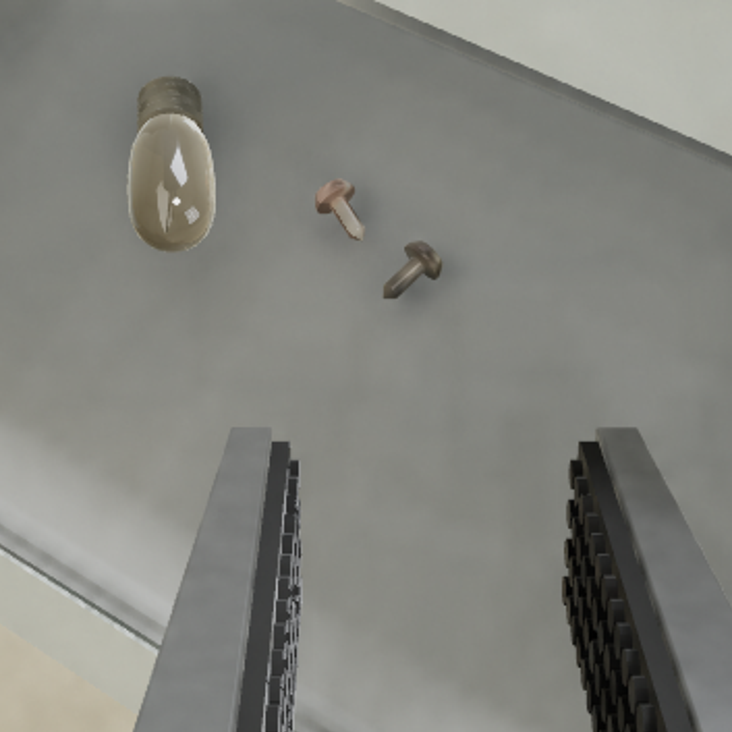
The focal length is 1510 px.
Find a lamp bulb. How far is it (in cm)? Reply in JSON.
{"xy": [173, 115], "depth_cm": 31.0}
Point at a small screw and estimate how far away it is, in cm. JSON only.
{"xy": [415, 268], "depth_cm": 29.6}
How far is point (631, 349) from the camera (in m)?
0.292
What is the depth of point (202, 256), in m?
0.308
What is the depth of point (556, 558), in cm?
26.3
